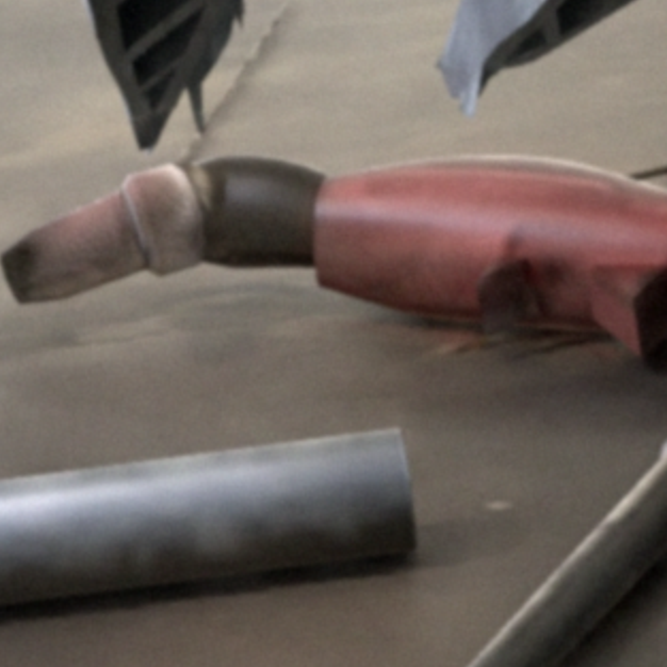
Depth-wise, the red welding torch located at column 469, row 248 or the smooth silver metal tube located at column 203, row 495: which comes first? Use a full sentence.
In the comparison between the red welding torch located at column 469, row 248 and the smooth silver metal tube located at column 203, row 495, the closer to the camera is the smooth silver metal tube.

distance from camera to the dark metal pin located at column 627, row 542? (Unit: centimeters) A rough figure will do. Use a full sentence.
As far as I can tell, the dark metal pin located at column 627, row 542 is 48 cm from the camera.

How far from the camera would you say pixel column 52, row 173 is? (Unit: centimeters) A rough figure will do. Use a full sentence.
From where the picture was taken, pixel column 52, row 173 is about 83 cm away.

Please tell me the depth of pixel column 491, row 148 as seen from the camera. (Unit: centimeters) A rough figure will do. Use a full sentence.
In this image, the depth of pixel column 491, row 148 is roughly 80 cm.

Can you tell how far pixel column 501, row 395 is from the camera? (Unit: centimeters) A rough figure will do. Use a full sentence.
From the lens, pixel column 501, row 395 is about 59 cm away.

